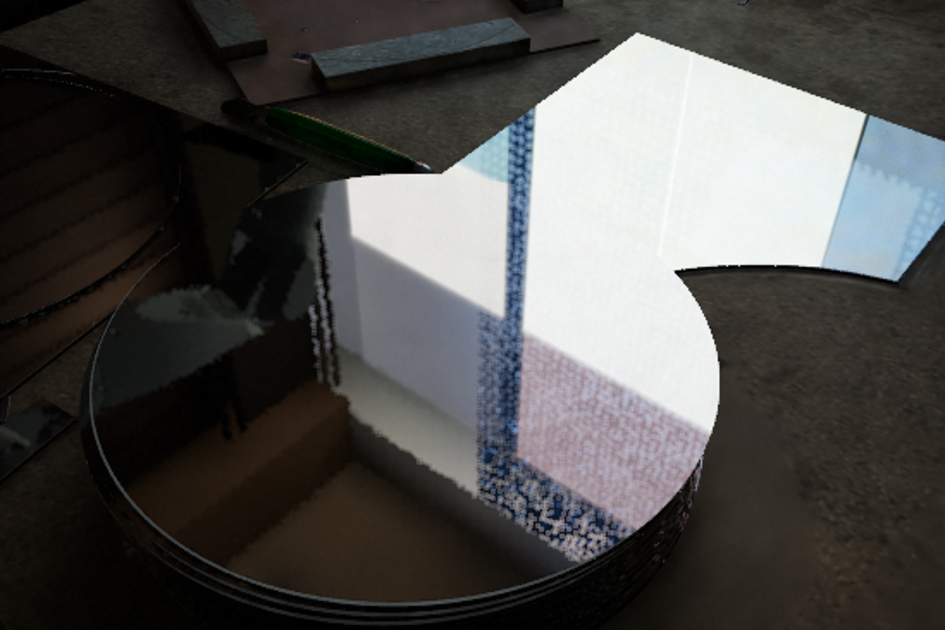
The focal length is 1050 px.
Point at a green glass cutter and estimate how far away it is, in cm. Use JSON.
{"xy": [300, 126], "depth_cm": 76.7}
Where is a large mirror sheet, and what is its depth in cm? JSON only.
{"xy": [654, 171], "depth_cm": 77.7}
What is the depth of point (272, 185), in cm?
73.7
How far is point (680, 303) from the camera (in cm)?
56.9
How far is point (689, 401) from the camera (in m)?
0.517
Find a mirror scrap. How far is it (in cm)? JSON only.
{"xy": [30, 422], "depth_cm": 56.9}
